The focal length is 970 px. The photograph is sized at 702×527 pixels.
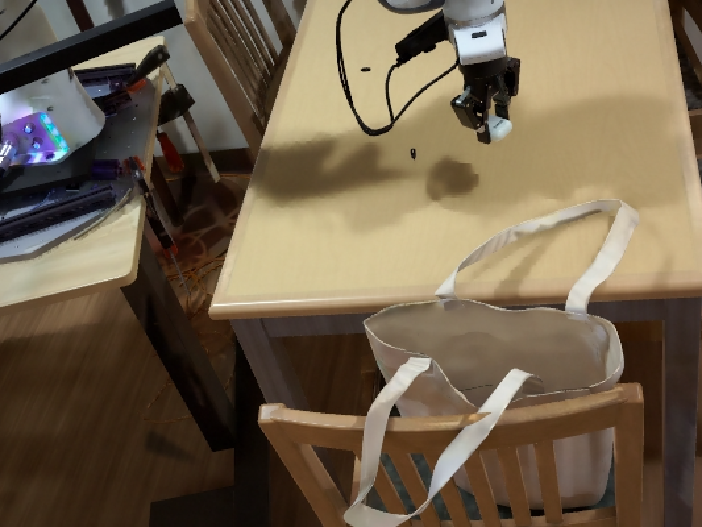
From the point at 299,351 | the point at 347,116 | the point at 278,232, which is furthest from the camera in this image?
the point at 299,351

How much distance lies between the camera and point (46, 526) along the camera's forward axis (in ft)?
7.41

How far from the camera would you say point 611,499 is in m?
1.50

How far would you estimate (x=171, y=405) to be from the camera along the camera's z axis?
8.013ft

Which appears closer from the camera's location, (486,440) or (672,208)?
(486,440)

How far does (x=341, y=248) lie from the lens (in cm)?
155.8

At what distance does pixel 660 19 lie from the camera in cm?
182.0

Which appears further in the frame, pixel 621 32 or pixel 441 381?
pixel 621 32

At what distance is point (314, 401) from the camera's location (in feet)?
7.71

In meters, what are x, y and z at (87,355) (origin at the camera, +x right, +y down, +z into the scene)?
(-0.715, 0.249, 2.639)

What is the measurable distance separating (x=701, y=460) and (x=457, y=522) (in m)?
0.83

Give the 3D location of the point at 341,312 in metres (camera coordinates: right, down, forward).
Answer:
(-0.014, 0.076, 1.488)

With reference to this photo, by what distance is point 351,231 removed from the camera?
1.58 metres

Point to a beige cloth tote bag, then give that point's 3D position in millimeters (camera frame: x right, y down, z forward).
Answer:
(547, 362), at (300, 152, 1479)

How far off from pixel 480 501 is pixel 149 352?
144.2cm

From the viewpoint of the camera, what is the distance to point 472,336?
1.42 m

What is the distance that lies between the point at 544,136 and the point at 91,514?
4.493ft

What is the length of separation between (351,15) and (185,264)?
1014 millimetres
